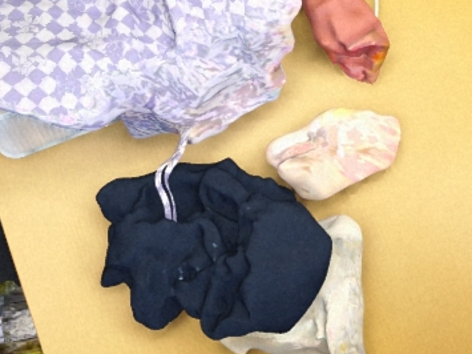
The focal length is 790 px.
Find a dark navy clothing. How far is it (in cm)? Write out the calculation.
Position in the image: (236, 258)
Edge pixels: (105, 261), (330, 237)
Span in pixels = sqrt((330 - 105)^2 + (261 - 237)^2) = 226 px
Physical span ≈ 25.3 cm
Depth = focal length * physical span / span in pixels = 790 * 25.3 / 226 = 88.4 cm
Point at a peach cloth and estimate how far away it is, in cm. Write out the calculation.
Position in the image: (351, 144)
Edge pixels: (318, 114), (354, 183)
Span in pixels = sqrt((354 - 318)^2 + (183 - 114)^2) = 78 px
Physical span ≈ 9.5 cm
Depth = focal length * physical span / span in pixels = 790 * 9.5 / 78 = 96.2 cm
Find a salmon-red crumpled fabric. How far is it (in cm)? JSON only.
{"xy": [326, 15], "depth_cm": 99.4}
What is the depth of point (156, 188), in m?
0.91
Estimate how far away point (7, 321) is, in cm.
129.4
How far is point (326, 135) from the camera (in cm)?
97.0
